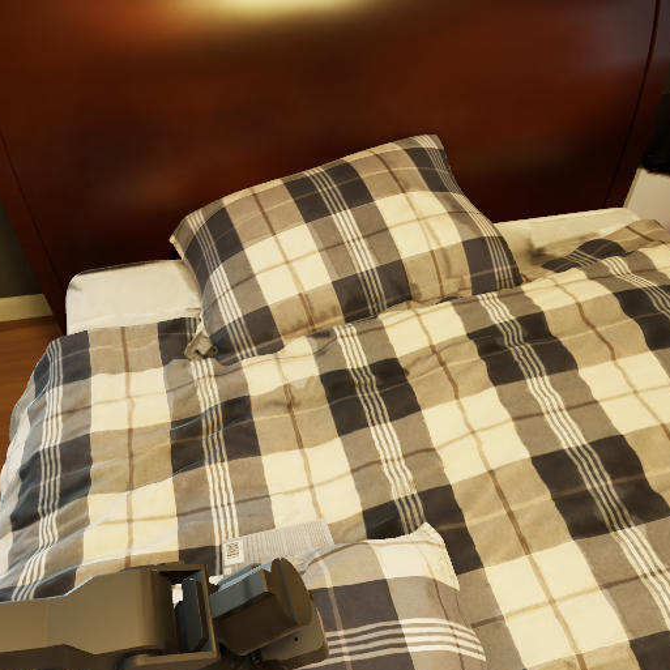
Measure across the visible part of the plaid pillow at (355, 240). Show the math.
Actual size ≈ 66.1 cm
Edge pixels: (195, 285), (476, 208)
Size in pixels = sqrt((476 - 195)^2 + (285 - 208)^2) = 291 px
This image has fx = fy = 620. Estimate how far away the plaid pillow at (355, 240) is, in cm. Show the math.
Depth = focal length * actual size / size in pixels = 620 * 66.1 / 291 = 140.8 cm
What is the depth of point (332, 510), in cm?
102.5
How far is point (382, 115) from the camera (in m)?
1.509
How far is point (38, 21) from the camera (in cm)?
135.2
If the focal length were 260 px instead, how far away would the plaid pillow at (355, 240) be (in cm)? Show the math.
Depth = focal length * actual size / size in pixels = 260 * 66.1 / 291 = 59.1 cm
